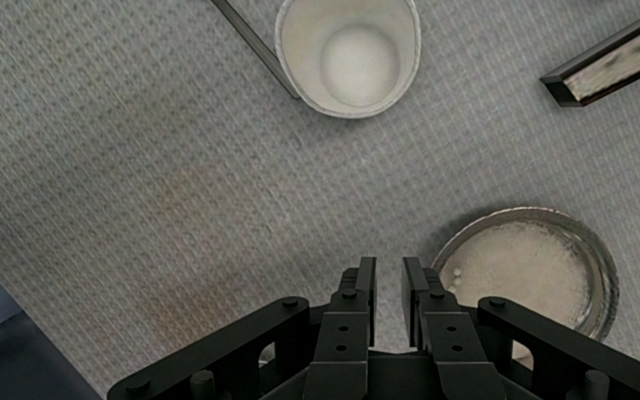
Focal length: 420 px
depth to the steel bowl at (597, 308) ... 27.2 centimeters
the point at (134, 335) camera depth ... 36.5 centimeters
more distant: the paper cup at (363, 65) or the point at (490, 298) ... the paper cup at (363, 65)
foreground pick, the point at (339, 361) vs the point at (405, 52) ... the point at (339, 361)
